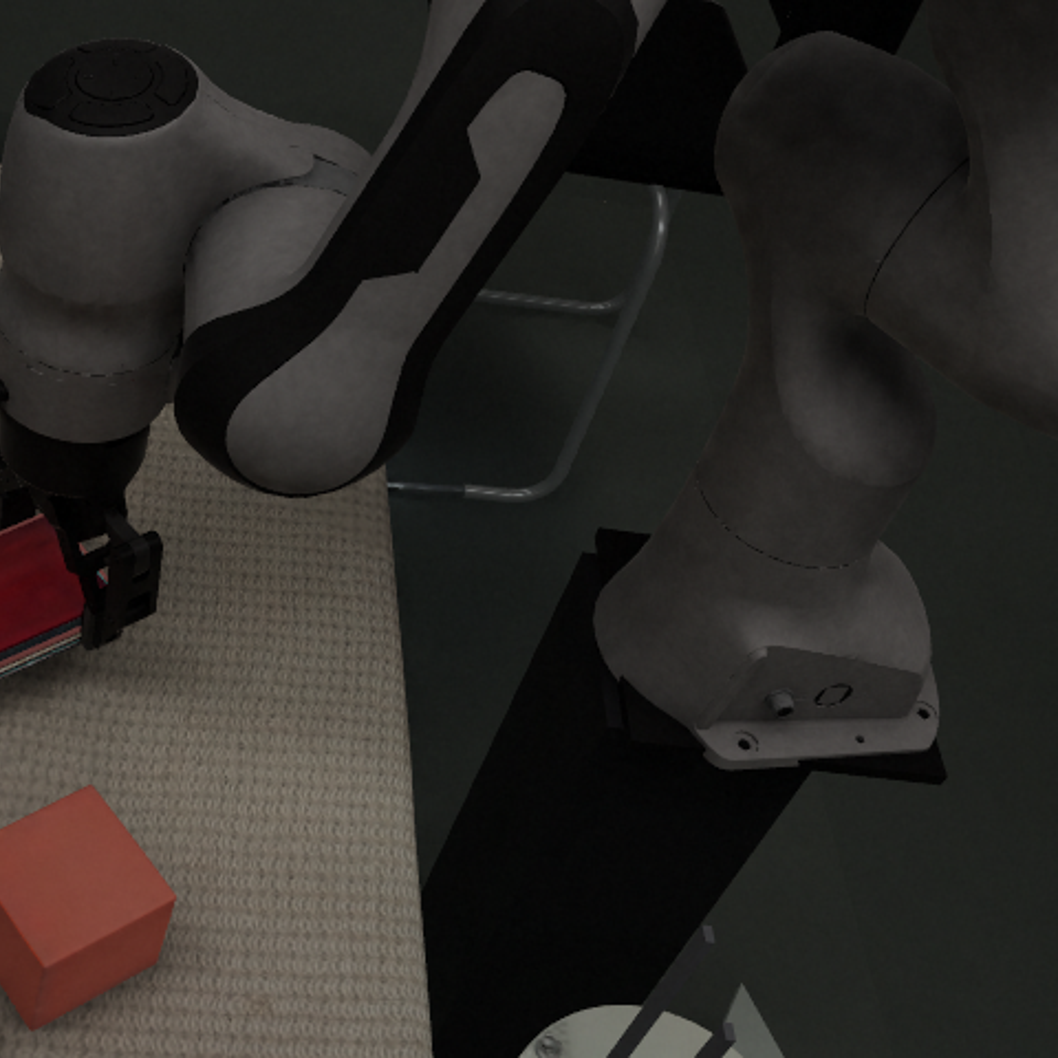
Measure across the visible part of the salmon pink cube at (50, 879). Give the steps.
Actual size ≈ 9.6 cm
Edge pixels: (18, 820), (110, 987)
Apparent size = √((110 - 18)² + (987 - 820)²) = 191 px
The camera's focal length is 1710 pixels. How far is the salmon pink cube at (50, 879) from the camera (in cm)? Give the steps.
Depth = focal length · actual size / apparent size = 1710 · 9.6 / 191 = 85.9 cm
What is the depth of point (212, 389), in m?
0.682
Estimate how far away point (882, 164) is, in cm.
80.1
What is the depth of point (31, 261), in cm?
73.0
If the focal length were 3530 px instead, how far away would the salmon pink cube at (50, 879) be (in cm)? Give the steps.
Depth = focal length · actual size / apparent size = 3530 · 9.6 / 191 = 177.4 cm
